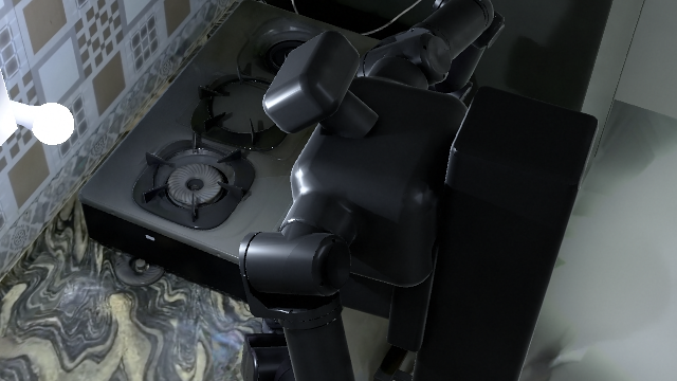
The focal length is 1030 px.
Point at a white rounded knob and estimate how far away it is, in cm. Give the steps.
Position in the image: (47, 124)
Edges: (40, 140), (42, 105)
Size in the image = √((42 - 40)² + (140 - 105)²) = 35 px
True size ≈ 4.9 cm
Depth = focal length × true size / size in the image = 1030 × 4.9 / 35 = 144.2 cm
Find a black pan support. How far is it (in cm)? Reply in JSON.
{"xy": [160, 209], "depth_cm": 204.7}
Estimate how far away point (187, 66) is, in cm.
234.4
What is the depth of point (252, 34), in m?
2.427
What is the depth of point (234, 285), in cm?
205.6
